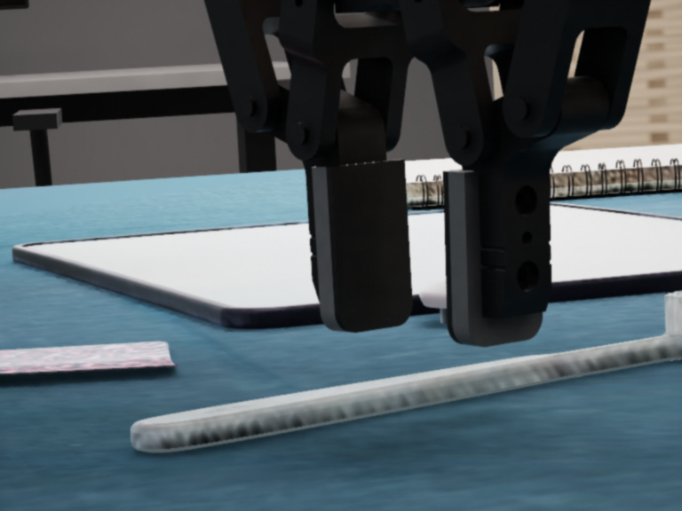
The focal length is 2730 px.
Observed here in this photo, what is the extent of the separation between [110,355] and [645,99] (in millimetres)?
1385

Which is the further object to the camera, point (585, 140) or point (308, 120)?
point (585, 140)

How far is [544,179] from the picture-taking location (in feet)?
1.895

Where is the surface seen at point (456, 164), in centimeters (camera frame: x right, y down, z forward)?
(5.6, -4.4, 131.0)

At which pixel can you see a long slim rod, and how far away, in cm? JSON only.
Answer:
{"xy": [160, 428], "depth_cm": 55.1}

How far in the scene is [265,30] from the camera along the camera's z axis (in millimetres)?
636

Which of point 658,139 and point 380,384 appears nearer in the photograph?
point 380,384

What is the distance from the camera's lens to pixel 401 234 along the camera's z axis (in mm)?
619

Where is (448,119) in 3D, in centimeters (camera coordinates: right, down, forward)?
(2.2, -2.9, 57.3)

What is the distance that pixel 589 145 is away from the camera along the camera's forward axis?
206.8 cm

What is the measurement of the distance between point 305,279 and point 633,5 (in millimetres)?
309

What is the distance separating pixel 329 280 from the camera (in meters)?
0.609

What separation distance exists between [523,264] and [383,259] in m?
0.047

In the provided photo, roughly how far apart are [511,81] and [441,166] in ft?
2.445

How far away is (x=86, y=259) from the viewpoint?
0.965 metres

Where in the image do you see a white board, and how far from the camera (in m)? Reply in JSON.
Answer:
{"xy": [249, 290], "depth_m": 0.824}

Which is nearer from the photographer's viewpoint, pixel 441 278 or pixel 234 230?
pixel 441 278

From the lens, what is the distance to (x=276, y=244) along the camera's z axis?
987mm

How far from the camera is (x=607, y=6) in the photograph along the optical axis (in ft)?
1.806

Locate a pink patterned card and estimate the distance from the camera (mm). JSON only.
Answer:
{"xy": [94, 360], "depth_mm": 707}
